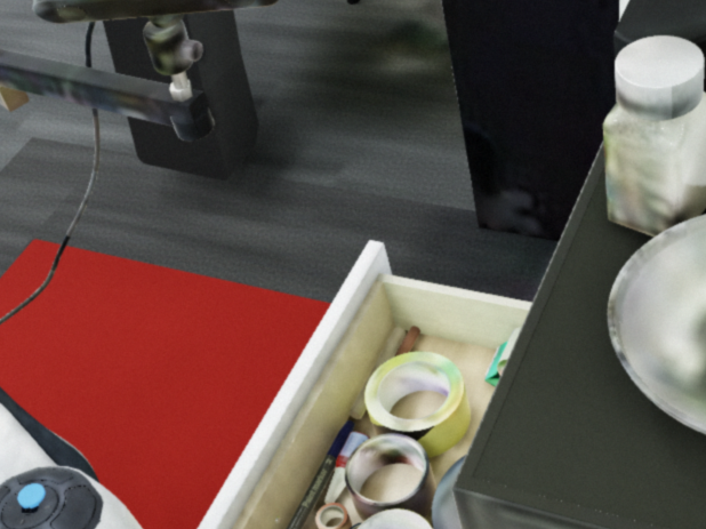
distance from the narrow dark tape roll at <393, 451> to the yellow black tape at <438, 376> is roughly 0.10 m
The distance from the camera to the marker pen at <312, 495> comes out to 1.17 m.
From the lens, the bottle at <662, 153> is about 0.53 m away.
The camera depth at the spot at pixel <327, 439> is 1.21 m.
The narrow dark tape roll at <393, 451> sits 1.18 m from the camera.
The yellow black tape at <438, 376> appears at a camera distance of 1.23 m.
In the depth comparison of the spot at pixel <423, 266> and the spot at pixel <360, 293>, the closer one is the spot at pixel <360, 293>.
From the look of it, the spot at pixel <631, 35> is 0.59 m from the camera.
